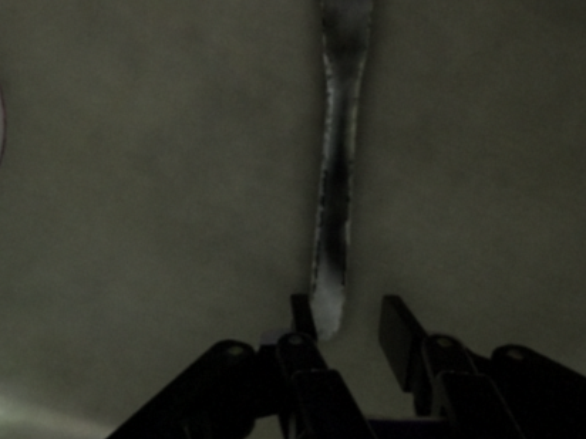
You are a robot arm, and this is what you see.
In the wrist view, how should the gripper be shifted to sit in line with pixel (225, 172)? [centimeters] Answer in a sentence. Go 4.8 centimeters to the left and 5.8 centimeters up.
In the wrist view, how should the gripper be shifted to sit in line with pixel (70, 416)? [centimeters] Answer in a sentence. Go 13.0 centimeters to the left and 6.3 centimeters down.
Measured only along the gripper's pointing direction, how far away from the fingertips is pixel (225, 172)? [centimeters] Tell me briefly. About 0.6 centimeters along the axis.
